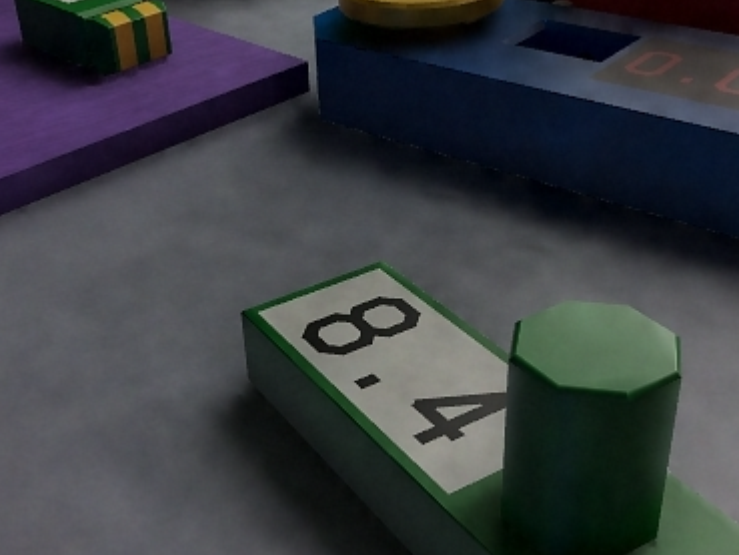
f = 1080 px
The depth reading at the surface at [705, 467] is 0.151 m.
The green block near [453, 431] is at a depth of 0.138 m.
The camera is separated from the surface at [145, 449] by 0.156 m.
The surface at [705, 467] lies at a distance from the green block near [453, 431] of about 0.038 m.
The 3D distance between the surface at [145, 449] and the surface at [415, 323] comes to 0.044 m.
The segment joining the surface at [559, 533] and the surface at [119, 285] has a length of 0.107 m.
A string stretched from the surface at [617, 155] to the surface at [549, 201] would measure 0.016 m.
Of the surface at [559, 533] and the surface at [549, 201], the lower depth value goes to the surface at [559, 533].
